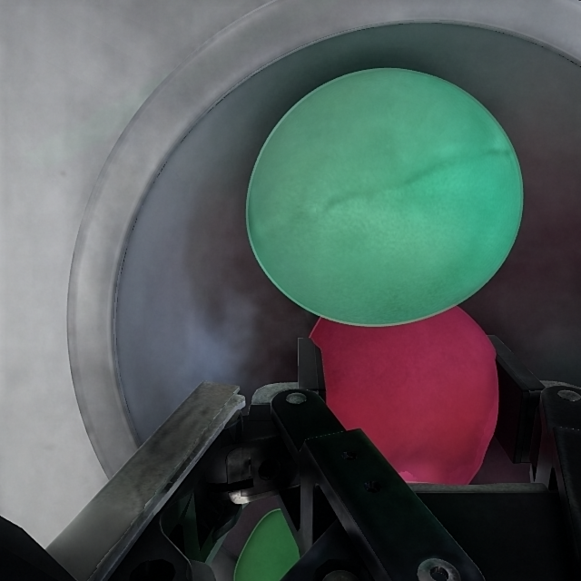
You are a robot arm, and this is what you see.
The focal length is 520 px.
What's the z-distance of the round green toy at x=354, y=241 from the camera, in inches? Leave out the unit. 4.3
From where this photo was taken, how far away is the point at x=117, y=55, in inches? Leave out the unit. 4.5
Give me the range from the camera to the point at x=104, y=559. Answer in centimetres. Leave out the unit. 7.1
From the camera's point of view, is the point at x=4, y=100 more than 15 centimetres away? No.
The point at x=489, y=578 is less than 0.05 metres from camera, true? No.
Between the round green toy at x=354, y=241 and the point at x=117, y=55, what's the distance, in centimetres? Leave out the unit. 6.6
